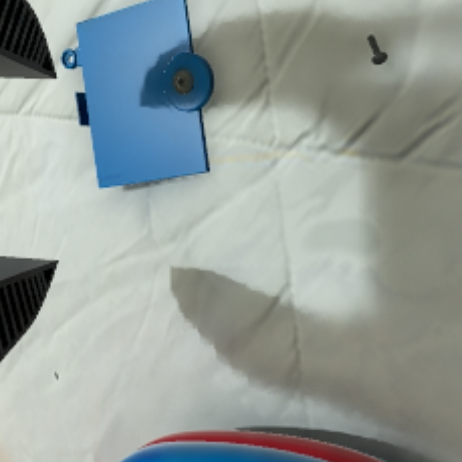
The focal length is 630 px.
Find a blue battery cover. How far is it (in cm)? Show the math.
Position in the image: (146, 89)
Edge pixels: (119, 10), (170, 177)
Span in pixels = sqrt((170 - 119)**2 + (177 - 10)**2) = 175 px
Physical span ~ 5.6 cm
Depth = focal length * physical span / span in pixels = 630 * 5.6 / 175 = 20.2 cm
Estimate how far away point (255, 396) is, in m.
0.194
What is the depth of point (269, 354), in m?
0.189
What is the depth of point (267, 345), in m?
0.189
